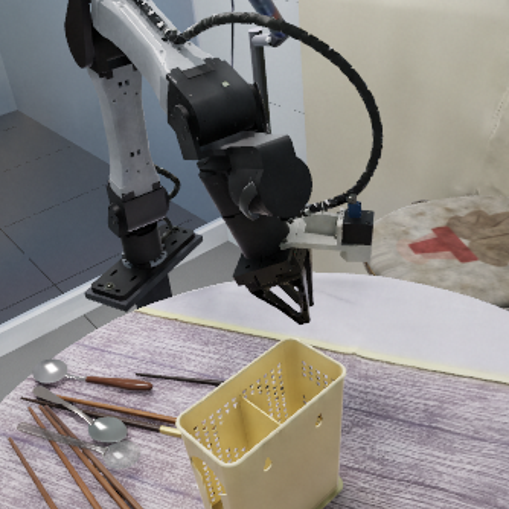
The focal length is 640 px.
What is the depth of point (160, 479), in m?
0.69
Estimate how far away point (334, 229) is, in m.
0.66
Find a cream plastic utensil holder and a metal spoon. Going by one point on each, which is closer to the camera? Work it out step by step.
Cream plastic utensil holder: at (297, 471), depth ≈ 57.3 cm
Metal spoon: at (51, 371), depth ≈ 85.5 cm
Comparison: 57.3 < 85.5
Closer: cream plastic utensil holder
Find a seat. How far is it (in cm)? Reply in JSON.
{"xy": [442, 236], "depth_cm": 118.3}
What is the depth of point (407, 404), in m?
0.72
